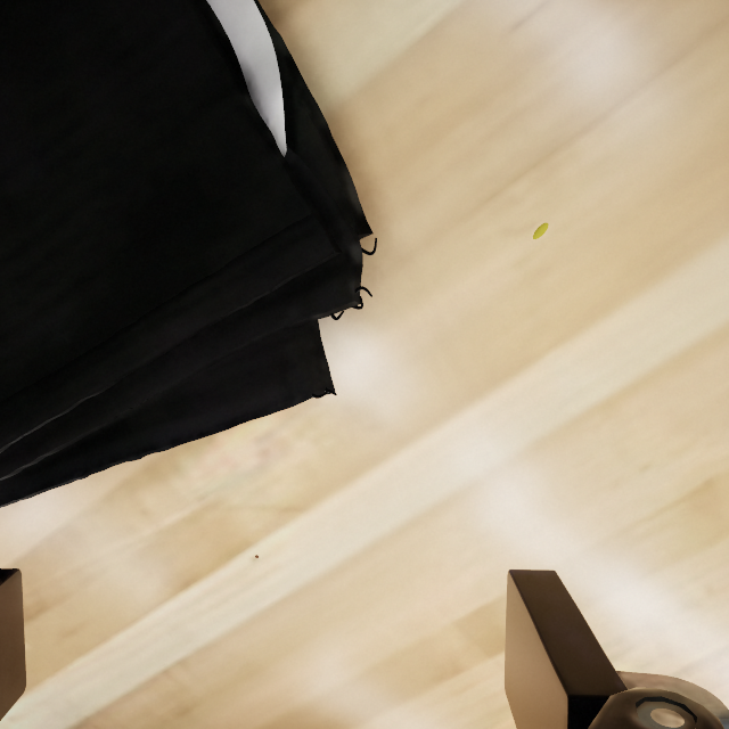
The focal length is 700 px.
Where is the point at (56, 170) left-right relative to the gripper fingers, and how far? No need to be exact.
left 7 cm
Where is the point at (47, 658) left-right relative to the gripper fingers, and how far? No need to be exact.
left 12 cm
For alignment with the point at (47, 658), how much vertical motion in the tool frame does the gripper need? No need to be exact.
down 11 cm
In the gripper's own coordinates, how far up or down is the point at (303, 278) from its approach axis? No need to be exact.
up 6 cm
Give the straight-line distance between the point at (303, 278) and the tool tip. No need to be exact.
10 cm
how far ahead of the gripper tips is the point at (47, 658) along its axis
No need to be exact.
17 cm
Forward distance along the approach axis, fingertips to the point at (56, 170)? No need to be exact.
7 cm
